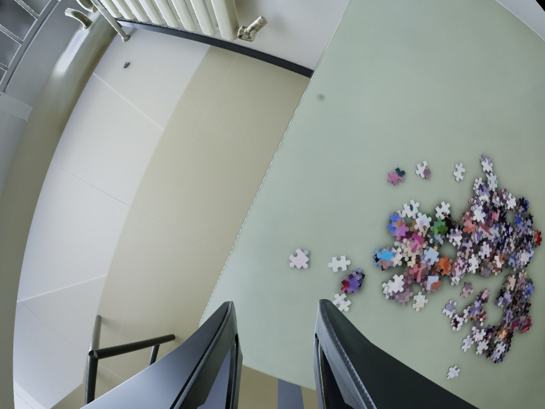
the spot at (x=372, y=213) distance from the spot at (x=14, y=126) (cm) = 152
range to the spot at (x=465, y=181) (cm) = 34
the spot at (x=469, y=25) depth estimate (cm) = 36
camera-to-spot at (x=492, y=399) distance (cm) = 32
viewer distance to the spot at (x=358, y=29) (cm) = 36
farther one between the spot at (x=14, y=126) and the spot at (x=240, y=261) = spot at (x=14, y=126)
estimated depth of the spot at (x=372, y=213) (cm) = 34
